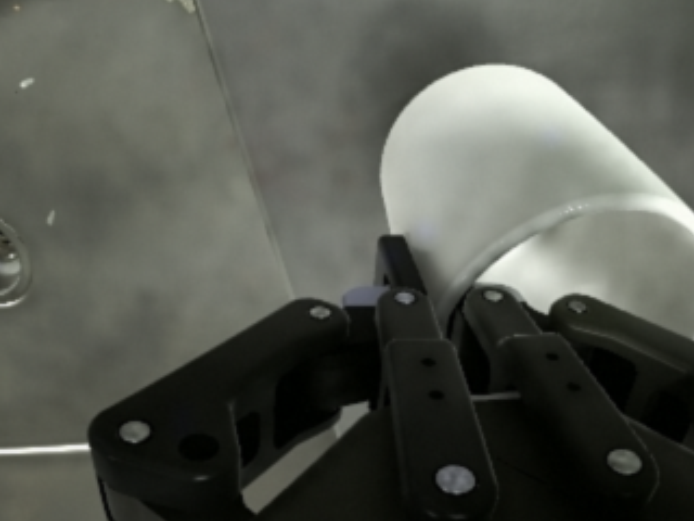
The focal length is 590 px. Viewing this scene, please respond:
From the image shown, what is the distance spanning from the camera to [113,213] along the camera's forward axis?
1.545 feet

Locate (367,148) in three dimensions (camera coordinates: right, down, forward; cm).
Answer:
(1.0, -5.2, 27.4)

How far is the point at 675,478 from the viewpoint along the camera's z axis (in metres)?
0.078

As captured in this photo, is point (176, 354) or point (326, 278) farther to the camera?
point (176, 354)

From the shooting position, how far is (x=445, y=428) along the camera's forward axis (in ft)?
0.267

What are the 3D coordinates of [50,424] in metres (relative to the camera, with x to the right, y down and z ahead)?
(-0.335, 0.201, 0.612)

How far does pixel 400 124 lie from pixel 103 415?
151 millimetres

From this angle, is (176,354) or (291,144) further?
(176,354)

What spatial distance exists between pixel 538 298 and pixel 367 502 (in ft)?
0.504

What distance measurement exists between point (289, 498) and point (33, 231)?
48.7 cm

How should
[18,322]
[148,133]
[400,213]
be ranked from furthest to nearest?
[18,322] > [148,133] > [400,213]

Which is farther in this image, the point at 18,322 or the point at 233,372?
the point at 18,322

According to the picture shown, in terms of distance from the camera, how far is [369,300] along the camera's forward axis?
13.6 centimetres

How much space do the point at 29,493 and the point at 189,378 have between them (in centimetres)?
64.2

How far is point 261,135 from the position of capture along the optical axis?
26.6cm

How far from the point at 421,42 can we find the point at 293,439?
0.625 ft

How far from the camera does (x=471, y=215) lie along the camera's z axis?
0.136 m

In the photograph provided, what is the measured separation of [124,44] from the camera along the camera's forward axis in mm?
390

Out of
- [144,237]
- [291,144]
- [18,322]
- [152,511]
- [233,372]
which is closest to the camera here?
[152,511]

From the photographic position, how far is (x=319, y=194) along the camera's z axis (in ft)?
0.935

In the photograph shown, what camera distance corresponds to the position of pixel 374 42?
0.245 m

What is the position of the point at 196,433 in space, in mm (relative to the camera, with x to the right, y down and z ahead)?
(-22, 26, 83)

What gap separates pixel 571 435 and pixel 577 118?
0.107m
